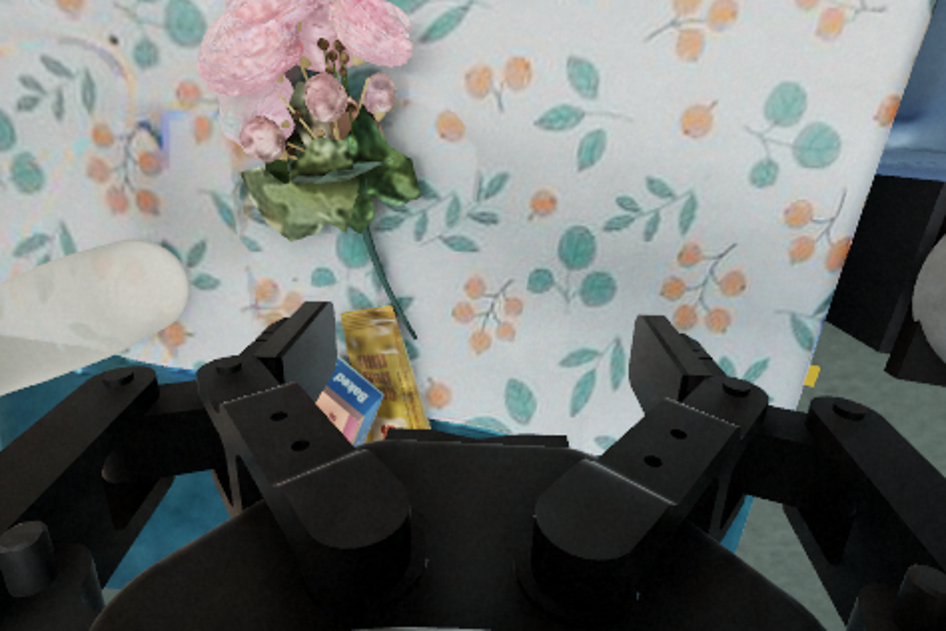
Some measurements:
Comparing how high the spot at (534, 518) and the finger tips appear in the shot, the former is lower.
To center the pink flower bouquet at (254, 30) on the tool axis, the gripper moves 0.140 meters to the left and 0.105 meters up.
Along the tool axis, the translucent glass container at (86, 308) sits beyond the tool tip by 0.173 meters.
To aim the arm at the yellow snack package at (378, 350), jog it 0.094 meters to the left and 0.132 meters down.
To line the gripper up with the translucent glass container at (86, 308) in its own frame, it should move 0.269 meters to the left and 0.065 meters down.
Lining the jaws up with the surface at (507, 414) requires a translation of 0.017 meters to the right and 0.198 meters down.
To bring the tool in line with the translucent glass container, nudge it left.
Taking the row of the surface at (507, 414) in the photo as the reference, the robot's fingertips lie above it.
